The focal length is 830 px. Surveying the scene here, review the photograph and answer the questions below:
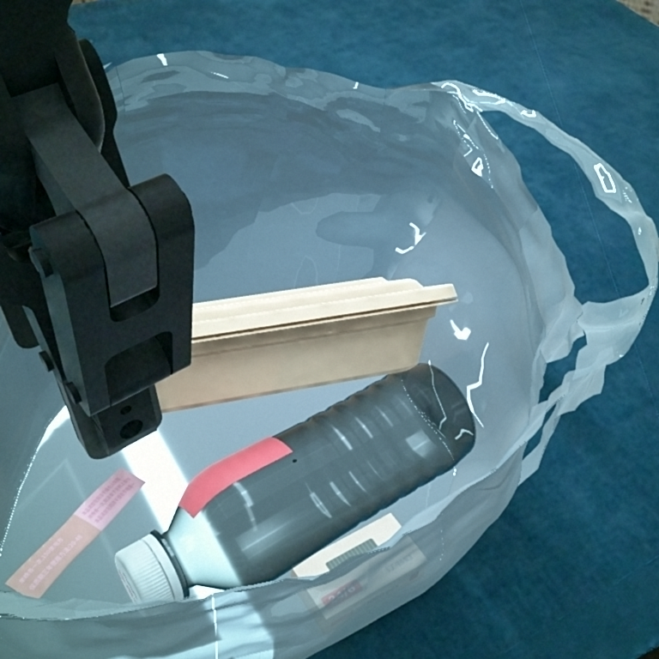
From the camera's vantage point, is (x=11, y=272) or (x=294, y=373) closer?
(x=11, y=272)

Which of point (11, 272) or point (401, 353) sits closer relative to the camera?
point (11, 272)

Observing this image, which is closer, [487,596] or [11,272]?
[11,272]

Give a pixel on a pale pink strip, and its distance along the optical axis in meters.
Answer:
(33, 577), 0.373 meters

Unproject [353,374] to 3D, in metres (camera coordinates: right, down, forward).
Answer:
(0.011, 0.021, 0.391)

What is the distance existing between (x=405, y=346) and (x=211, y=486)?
11.2cm

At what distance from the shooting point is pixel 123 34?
0.728 m

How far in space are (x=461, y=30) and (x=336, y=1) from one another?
12.4 centimetres

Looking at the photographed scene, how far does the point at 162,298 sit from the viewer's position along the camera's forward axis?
6.07 inches

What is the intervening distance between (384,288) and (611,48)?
0.521m

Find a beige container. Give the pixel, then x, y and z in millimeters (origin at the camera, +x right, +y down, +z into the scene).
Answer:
(300, 357), at (-13, 13, 381)

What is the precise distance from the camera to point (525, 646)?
37.5 cm

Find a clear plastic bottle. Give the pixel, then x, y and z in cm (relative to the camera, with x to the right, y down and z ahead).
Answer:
[266, 531], at (-2.6, 8.4, 34.7)

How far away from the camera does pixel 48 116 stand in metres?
0.145

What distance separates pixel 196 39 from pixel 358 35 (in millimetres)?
146

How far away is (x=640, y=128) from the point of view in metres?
0.689

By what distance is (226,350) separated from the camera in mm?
366

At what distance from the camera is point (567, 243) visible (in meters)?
0.577

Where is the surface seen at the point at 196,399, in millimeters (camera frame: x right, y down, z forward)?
(-59, 31, 373)

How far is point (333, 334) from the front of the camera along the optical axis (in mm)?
380
